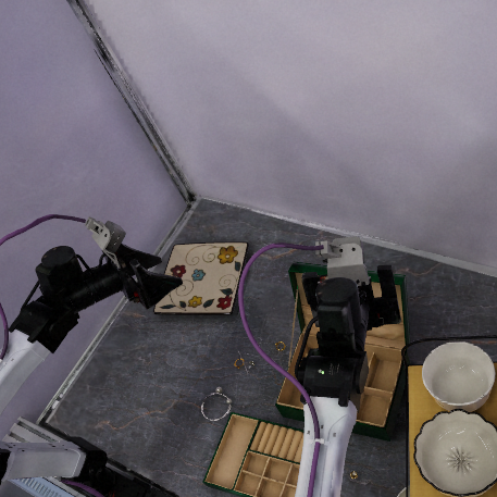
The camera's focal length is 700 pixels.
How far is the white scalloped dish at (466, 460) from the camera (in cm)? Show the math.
True size: about 13.8 cm
Opposite edges: (434, 488), (485, 418)
Size in the image = sqrt((485 - 434)^2 + (488 - 418)^2) = 87 px
Depth = focal length * true size / size in the image = 700 * 13.8 / 87 = 111.0 cm
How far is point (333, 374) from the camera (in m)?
0.903
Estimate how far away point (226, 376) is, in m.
1.543
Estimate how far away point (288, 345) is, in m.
1.544
